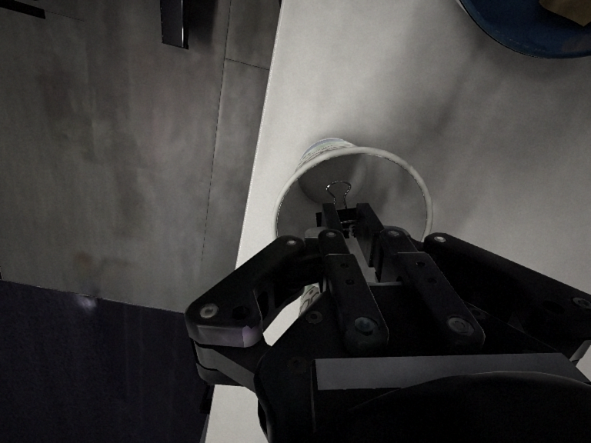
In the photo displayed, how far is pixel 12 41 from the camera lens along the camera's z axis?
0.944 metres

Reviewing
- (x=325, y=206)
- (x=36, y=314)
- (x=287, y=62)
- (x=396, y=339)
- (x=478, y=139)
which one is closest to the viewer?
(x=396, y=339)

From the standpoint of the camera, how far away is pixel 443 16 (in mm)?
209

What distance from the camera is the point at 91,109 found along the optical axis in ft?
3.397

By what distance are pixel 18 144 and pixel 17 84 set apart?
22.6cm

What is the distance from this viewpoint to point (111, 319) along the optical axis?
4.880 ft

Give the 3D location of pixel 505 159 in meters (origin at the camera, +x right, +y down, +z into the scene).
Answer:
(0.189, -0.056, 0.255)

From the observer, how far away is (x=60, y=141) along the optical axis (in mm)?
1087

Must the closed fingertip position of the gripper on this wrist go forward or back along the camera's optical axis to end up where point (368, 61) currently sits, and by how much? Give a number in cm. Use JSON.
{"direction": "forward", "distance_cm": 4.8}

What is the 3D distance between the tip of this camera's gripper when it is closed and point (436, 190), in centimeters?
14.3

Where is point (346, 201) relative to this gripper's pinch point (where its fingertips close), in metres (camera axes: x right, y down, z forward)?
(0.018, -0.017, 0.090)

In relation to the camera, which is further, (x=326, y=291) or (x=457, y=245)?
(x=457, y=245)

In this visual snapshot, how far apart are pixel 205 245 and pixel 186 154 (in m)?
0.411

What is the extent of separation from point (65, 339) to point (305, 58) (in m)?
1.996

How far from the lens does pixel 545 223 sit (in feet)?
0.928

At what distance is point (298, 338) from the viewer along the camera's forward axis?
8.1cm

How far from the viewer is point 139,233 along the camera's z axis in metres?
1.260

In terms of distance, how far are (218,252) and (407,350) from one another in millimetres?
1288

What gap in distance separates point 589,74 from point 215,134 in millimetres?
1022

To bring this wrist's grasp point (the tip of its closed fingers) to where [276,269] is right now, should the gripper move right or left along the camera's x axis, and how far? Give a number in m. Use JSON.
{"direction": "left", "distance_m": 0.037}

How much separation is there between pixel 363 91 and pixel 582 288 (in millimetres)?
333

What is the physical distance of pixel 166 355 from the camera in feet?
5.268

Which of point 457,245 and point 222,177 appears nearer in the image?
point 457,245

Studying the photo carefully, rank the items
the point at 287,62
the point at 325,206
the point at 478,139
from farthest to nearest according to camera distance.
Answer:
1. the point at 478,139
2. the point at 287,62
3. the point at 325,206

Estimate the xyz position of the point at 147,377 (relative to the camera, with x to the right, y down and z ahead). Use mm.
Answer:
(-880, 926, 1688)

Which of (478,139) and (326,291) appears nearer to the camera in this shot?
(326,291)

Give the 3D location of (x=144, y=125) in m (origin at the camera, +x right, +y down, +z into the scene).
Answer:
(-0.564, -0.357, 1.059)
